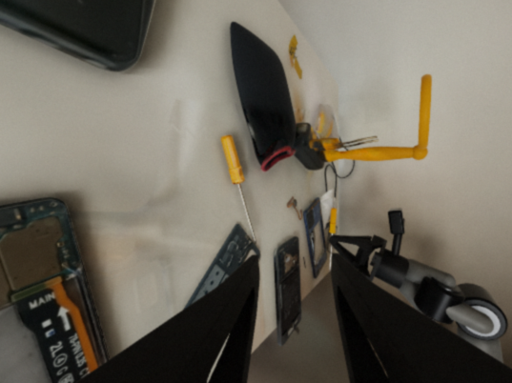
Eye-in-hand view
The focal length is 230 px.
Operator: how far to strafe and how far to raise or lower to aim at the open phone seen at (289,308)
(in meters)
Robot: The offset is 0.004 m to the left and 0.246 m down.
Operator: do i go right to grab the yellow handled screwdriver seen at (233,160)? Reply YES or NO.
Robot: NO.
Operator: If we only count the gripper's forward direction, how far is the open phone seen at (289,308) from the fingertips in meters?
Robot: It's 0.178 m.
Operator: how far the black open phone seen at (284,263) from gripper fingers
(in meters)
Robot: Close to 0.252 m.
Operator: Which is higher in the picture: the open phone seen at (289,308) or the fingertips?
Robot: In the picture, the fingertips appear higher than the open phone seen at (289,308).
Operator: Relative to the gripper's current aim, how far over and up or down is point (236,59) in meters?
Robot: Move the gripper 0.062 m to the left and 0.113 m up.
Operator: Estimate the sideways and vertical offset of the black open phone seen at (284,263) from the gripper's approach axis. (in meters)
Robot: In the gripper's frame, pointing the fingers straight at the black open phone seen at (284,263) calls for a shift of 0.012 m to the left and 0.166 m down.
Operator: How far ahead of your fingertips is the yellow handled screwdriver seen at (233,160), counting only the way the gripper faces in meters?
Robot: Something like 0.147 m.
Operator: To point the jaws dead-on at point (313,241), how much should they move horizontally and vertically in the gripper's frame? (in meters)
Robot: The sideways and vertical offset from the gripper's axis to point (313,241) is 0.044 m to the right and 0.203 m down.
